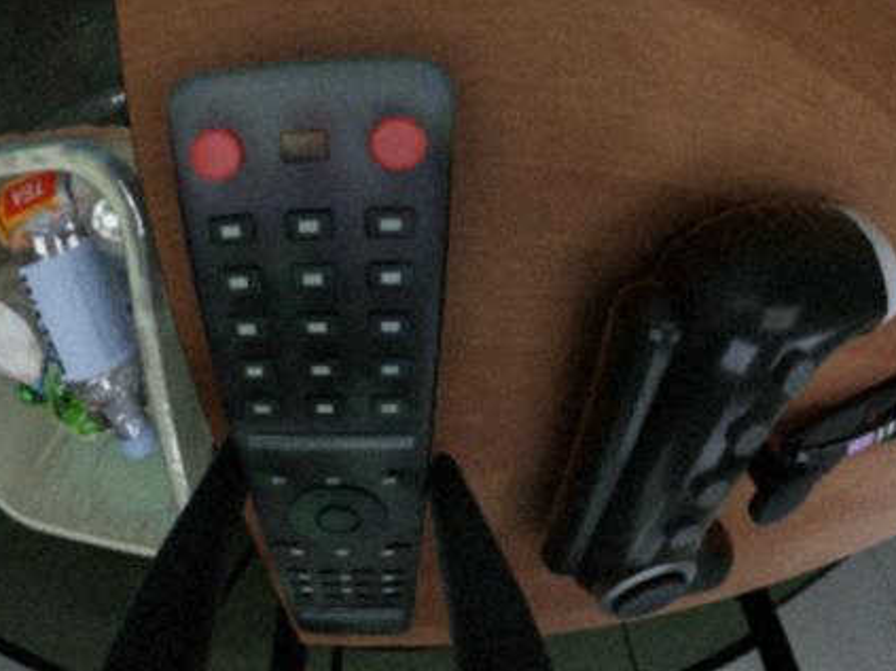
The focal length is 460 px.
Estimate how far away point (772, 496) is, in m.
0.080
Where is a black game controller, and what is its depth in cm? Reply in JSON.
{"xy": [619, 509], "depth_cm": 11.2}
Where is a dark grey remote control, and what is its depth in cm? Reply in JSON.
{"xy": [261, 157], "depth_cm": 6.1}
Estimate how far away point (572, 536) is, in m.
0.127
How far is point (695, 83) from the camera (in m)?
0.065
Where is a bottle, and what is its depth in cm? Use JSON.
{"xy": [75, 263], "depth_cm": 23.0}
